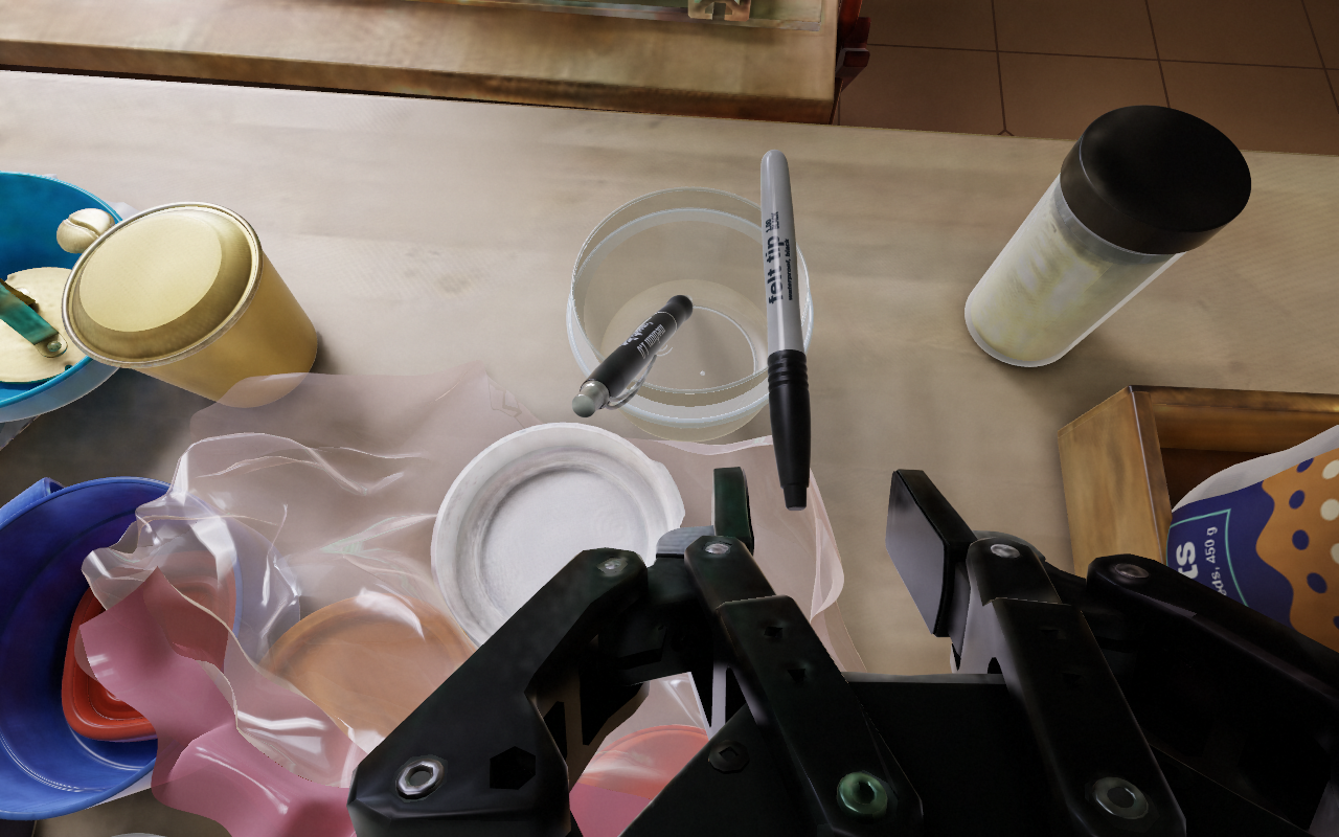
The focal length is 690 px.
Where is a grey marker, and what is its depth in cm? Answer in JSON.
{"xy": [785, 297], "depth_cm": 23.1}
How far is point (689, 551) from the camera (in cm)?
12.2
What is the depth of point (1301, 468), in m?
0.182
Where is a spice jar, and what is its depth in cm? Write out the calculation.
Location: (1015, 314)
Opposite edges: (1007, 243), (1108, 317)
Span in the image = √((1108 - 1007)² + (317 - 243)²) = 125 px
True span ≈ 4.7 cm
Distance from the camera = focal length · true span / span in the image = 690 · 4.7 / 125 = 25.9 cm
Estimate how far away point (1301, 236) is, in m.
0.330
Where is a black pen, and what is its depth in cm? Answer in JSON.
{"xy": [628, 362], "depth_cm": 21.4}
